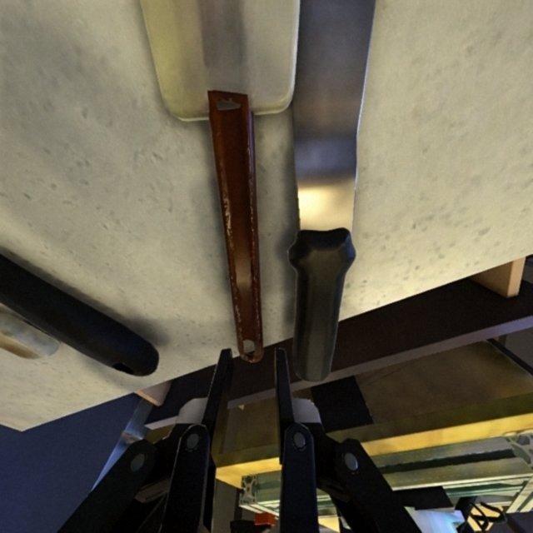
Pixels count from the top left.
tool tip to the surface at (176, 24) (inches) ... 6
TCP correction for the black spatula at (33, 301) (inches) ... 5 left, 2 up
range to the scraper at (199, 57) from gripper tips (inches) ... 6
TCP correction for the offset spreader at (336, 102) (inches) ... 1 right, 5 up
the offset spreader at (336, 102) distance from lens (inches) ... 3
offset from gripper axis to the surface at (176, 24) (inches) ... 1 left, 6 up
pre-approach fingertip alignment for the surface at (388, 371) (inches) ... 11 right, 10 down
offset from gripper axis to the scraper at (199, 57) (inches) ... 1 left, 6 up
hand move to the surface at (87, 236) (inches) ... 4 left, 3 up, 1 forward
